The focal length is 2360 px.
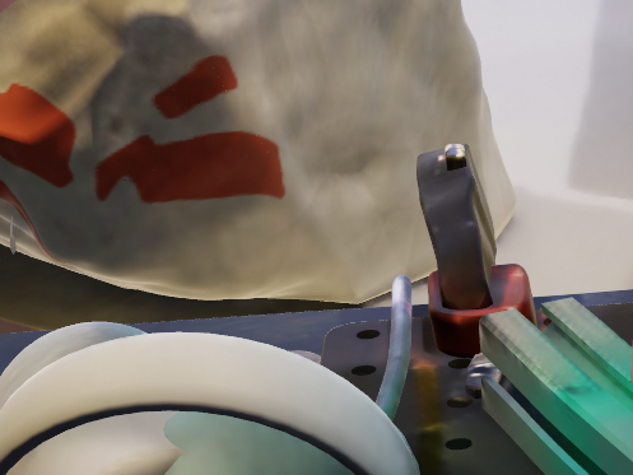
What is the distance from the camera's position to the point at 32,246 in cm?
96.0

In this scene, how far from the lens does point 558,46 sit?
128.7cm

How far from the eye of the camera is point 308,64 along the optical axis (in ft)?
2.856

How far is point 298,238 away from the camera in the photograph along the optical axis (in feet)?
2.954

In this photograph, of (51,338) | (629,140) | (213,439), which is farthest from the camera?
(629,140)

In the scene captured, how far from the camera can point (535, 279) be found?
0.943 m

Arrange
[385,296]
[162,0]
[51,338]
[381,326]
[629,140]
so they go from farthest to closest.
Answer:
[629,140] > [385,296] > [162,0] > [381,326] > [51,338]

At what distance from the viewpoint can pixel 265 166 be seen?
871 mm

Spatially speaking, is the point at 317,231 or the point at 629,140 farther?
the point at 629,140

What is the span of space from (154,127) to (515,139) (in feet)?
1.017

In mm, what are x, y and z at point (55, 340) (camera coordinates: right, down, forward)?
(-63, 25, 570)

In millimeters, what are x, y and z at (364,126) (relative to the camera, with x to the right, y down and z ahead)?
(18, -42, 897)

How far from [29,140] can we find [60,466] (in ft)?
1.266

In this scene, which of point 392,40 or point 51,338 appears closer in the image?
point 51,338

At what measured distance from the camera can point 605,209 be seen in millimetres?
1017

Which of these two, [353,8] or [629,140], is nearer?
[353,8]

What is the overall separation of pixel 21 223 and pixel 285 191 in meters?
0.118

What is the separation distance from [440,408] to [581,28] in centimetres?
75.6

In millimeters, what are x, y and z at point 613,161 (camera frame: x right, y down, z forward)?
(136, -35, 1081)

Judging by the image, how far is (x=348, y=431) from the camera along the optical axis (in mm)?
432

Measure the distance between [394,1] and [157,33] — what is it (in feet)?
0.338

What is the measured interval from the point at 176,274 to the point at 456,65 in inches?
5.40

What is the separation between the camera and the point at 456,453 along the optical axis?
0.563 metres
